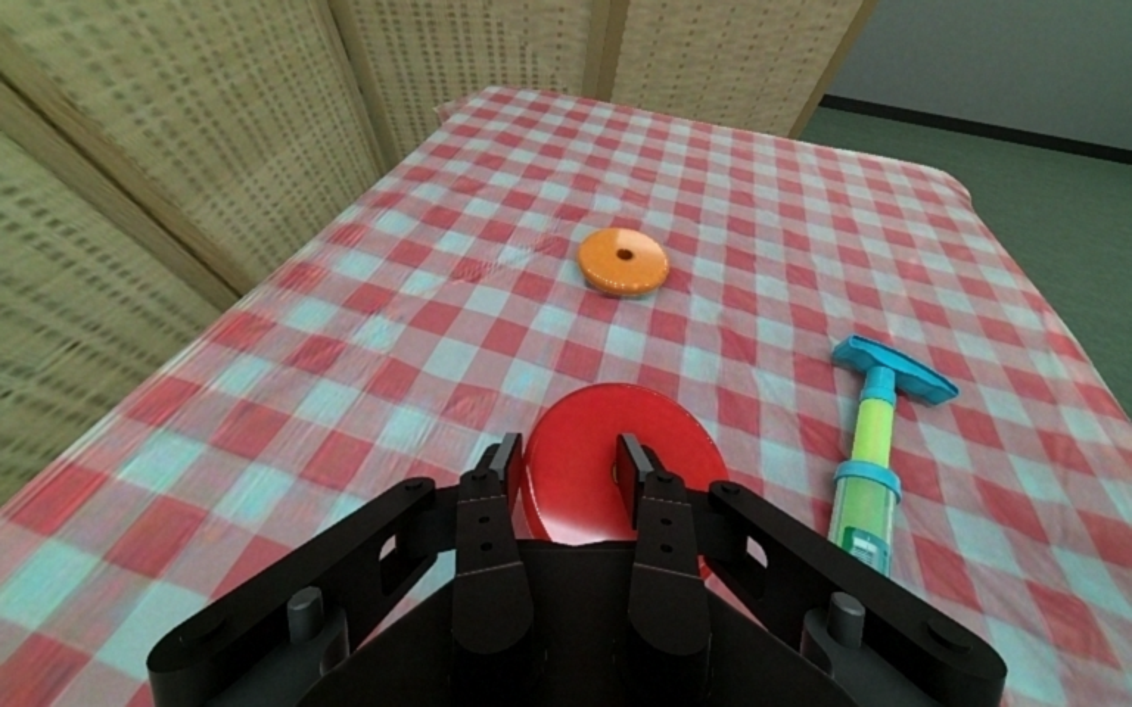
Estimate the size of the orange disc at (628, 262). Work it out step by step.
True span ≈ 8.5 cm
Endpoints: (577, 262), (668, 262)
Span in pixels = 668 - 577 = 91 px
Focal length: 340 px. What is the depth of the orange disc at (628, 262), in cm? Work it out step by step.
Distance from the camera = focal length × true span / span in pixels = 340 × 8.5 / 91 = 31.8 cm
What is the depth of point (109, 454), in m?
0.20
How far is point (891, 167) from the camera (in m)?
0.49
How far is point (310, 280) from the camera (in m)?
0.29
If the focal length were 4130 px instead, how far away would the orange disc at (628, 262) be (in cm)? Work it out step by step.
Distance from the camera = focal length × true span / span in pixels = 4130 × 8.5 / 91 = 385.8 cm
